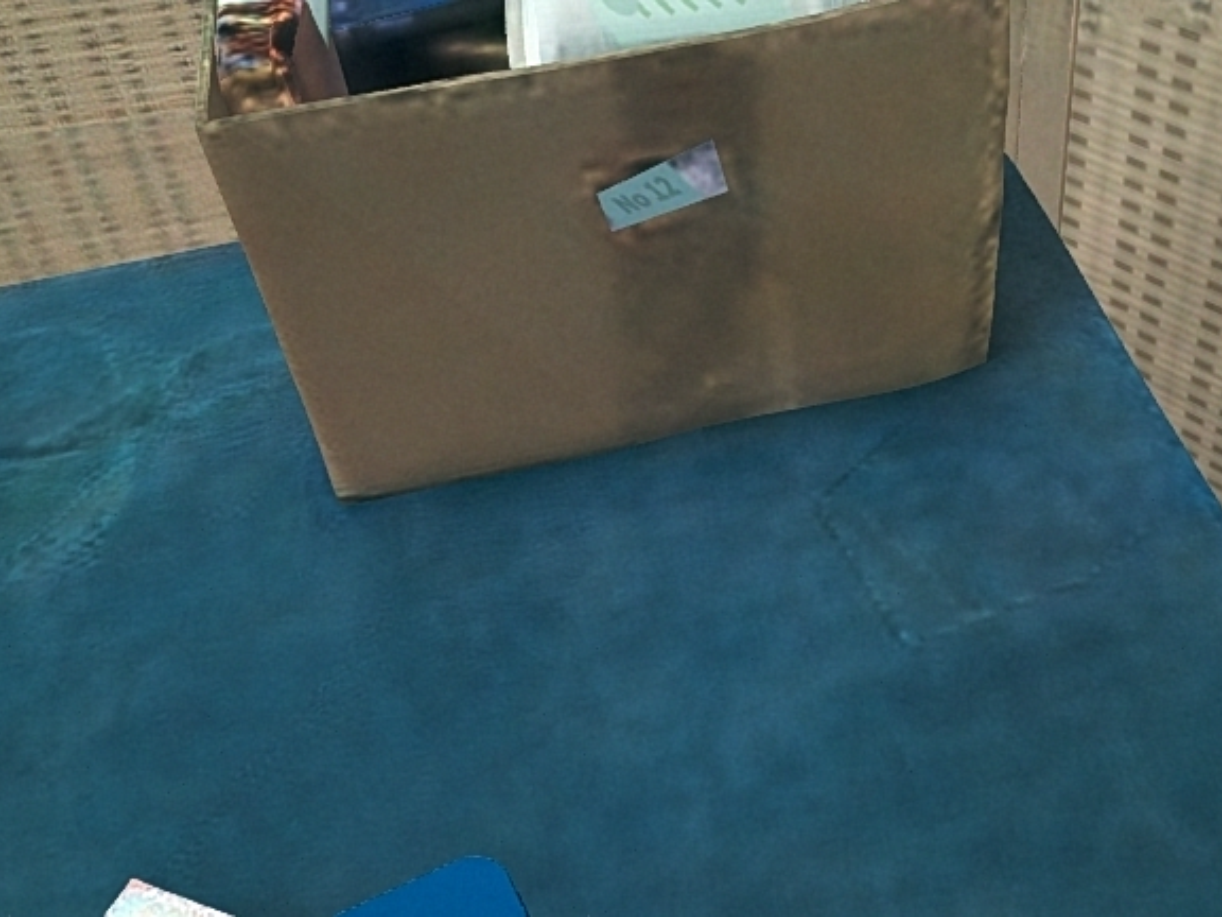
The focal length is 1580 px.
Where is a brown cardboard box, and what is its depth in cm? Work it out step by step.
Pixel: (529, 325)
Edges: (243, 252), (997, 252)
Size in pixels = 997 - 243 = 754 px
Physical size ≈ 23.6 cm
Distance = focal length × physical size / size in pixels = 1580 × 23.6 / 754 = 49.5 cm
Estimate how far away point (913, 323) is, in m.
0.528
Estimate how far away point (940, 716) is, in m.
0.455
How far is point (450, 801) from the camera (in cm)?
44.9
